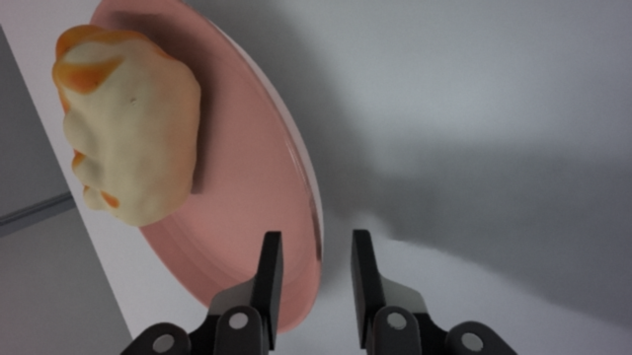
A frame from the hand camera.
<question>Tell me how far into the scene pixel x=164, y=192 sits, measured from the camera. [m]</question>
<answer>about 0.192 m</answer>
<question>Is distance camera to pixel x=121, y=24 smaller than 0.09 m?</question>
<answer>no</answer>
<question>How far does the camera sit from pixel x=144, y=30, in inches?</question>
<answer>about 7.1 in</answer>
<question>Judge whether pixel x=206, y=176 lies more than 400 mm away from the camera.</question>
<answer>no</answer>
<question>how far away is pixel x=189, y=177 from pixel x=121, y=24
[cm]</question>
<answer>about 8.9 cm</answer>
